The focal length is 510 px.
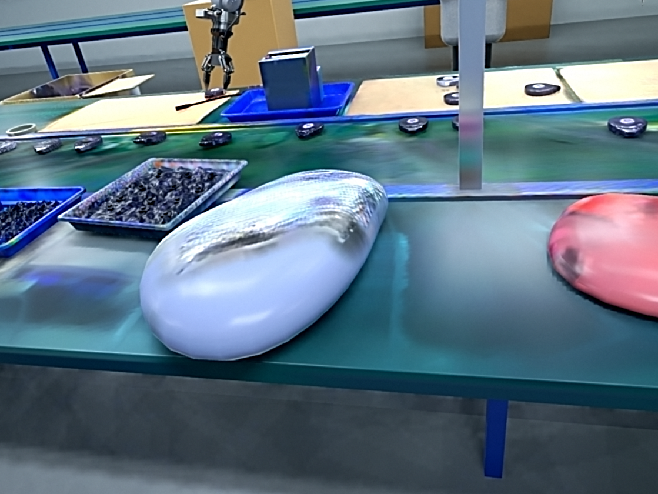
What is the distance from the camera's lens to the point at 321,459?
1327mm

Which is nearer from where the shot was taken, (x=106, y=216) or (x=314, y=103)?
(x=106, y=216)

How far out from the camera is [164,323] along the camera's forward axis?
55.0 centimetres

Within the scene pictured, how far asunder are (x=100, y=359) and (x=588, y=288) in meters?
0.599

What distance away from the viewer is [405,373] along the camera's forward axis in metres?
0.544

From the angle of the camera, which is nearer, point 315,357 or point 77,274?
point 315,357

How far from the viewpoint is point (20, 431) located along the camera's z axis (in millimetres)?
1529

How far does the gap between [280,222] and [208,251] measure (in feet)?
0.335

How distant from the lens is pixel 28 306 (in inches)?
29.06

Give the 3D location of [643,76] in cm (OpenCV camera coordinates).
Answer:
(80.4, -43.7, 129.3)

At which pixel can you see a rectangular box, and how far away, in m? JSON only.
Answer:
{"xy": [293, 67], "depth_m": 1.286}

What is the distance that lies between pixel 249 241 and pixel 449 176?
0.464m

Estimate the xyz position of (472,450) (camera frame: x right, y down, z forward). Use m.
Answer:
(0.363, 0.515, 1.297)

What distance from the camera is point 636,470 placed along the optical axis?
1204 millimetres

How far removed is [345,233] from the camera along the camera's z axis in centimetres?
63.8

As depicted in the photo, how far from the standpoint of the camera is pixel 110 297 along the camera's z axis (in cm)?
73.1

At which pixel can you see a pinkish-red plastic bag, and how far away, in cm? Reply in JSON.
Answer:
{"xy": [638, 232], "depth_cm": 63.2}

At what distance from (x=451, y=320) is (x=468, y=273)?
100mm

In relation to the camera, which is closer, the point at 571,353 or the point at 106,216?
the point at 571,353
